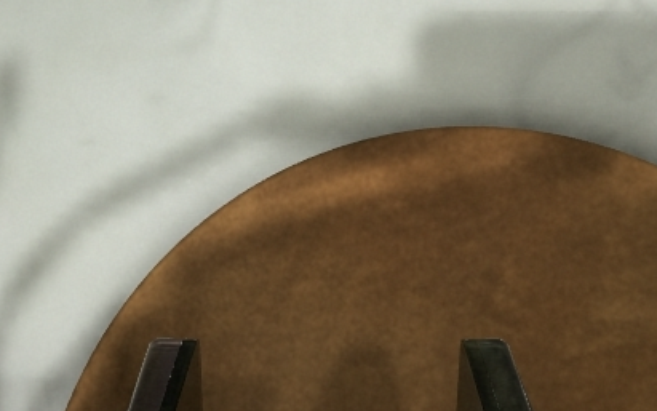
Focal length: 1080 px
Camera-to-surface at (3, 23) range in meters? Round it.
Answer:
0.29 meters
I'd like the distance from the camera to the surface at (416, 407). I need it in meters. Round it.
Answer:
0.22 meters
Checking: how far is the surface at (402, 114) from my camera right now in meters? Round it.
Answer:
0.25 meters
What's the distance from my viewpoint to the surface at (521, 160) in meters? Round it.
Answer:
0.23 meters
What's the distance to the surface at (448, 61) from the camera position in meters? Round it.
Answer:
0.25 meters
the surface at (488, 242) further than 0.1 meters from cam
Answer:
yes
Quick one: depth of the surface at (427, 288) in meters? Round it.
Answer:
0.23 meters
